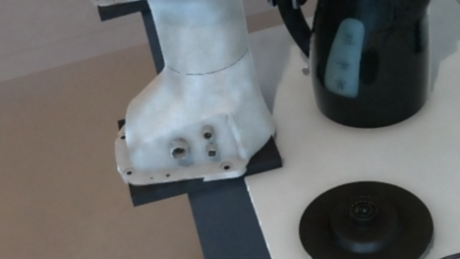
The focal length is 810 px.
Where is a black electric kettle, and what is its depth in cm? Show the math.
Position in the image: (370, 66)
Edges: (290, 35), (430, 37)
Apparent span = sqrt((430 - 290)^2 + (37 - 35)^2) = 140 px
Actual span: about 19.3 cm
Depth = focal length * actual span / apparent span = 810 * 19.3 / 140 = 111.7 cm
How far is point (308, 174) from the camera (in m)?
1.050
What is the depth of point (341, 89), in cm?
105.8
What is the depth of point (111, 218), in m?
2.191
